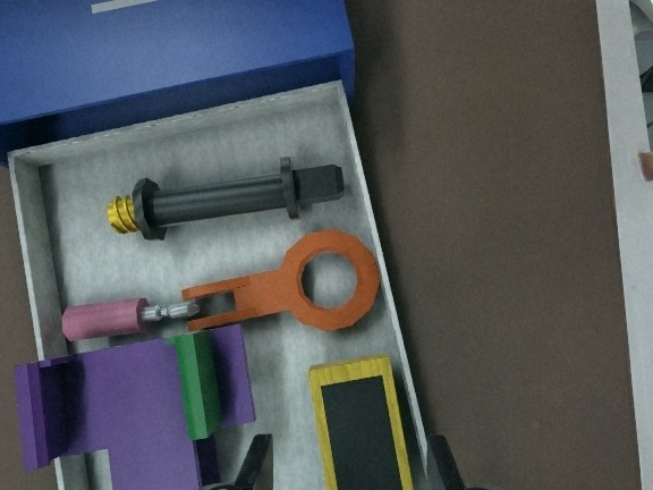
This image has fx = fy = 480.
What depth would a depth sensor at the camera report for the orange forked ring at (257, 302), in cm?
About 25.2 centimeters
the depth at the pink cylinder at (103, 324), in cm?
About 25.3 centimeters
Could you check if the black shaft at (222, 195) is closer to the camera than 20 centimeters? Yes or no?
No
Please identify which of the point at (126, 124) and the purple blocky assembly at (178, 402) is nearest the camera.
The purple blocky assembly at (178, 402)
